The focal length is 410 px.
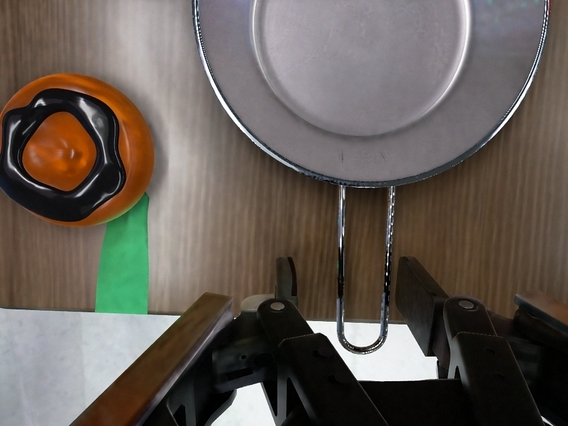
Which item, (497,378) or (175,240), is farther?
(175,240)

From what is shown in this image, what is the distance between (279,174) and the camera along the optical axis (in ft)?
0.605

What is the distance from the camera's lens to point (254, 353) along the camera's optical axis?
11.6 cm

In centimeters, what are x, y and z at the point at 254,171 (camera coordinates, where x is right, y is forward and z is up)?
(-1.3, 18.4, 1.9)

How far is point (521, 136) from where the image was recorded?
0.185 meters

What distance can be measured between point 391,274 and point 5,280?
6.98 inches

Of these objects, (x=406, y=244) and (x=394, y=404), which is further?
(x=406, y=244)

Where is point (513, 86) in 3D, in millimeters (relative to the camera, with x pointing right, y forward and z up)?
(91, 161, 50)

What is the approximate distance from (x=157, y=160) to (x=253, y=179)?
4.4 centimetres

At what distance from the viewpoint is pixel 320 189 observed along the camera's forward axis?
0.609 feet

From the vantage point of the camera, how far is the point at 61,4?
17.5 cm

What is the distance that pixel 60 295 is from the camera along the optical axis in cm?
18.8

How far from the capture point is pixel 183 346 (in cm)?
9.6

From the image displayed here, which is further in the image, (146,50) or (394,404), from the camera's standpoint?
(146,50)

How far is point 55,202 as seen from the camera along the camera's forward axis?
15.7cm

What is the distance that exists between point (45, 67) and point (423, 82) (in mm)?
165

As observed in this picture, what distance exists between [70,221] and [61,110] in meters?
0.042
